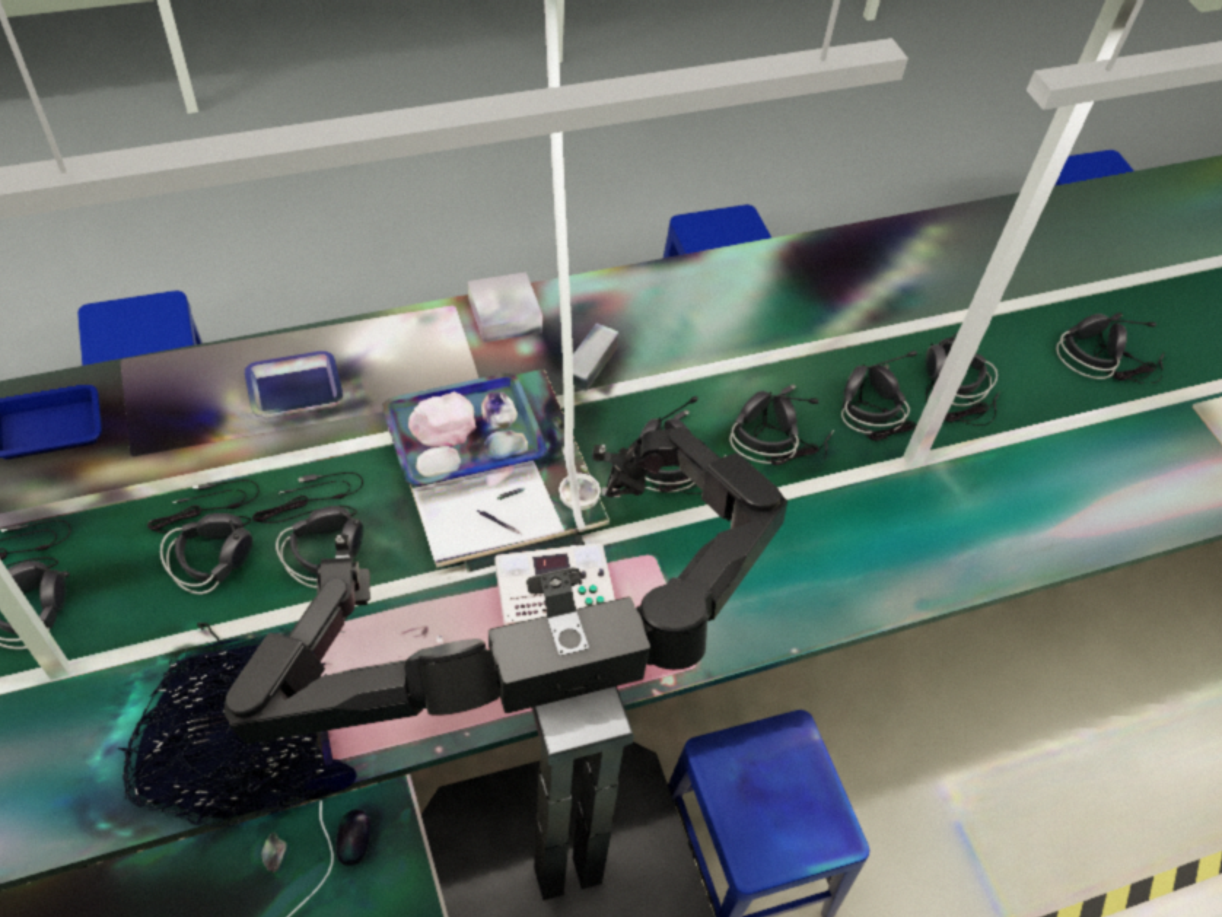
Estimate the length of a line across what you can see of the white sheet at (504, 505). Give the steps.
Real size ≈ 29.4 cm
Edges: (424, 525), (549, 495)
Apparent size = √((549 - 424)² + (525 - 495)²) = 129 px
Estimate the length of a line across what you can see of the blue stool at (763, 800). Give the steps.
Real size ≈ 47.7 cm
Edges: (743, 724), (794, 910)
Apparent size = √((794 - 743)² + (910 - 724)²) = 193 px
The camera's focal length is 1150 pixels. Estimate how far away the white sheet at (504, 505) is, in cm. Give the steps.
Distance from the camera = focal length · real size / apparent size = 1150 · 29.4 / 129 = 262.1 cm
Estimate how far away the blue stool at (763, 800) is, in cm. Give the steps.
Distance from the camera = focal length · real size / apparent size = 1150 · 47.7 / 193 = 284.2 cm
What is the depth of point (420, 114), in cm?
147.3
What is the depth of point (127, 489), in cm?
266.3
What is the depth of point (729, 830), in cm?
259.7
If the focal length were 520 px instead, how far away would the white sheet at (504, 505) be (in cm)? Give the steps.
Distance from the camera = focal length · real size / apparent size = 520 · 29.4 / 129 = 118.5 cm
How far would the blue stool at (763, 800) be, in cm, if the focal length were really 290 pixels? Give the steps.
Distance from the camera = focal length · real size / apparent size = 290 · 47.7 / 193 = 71.7 cm
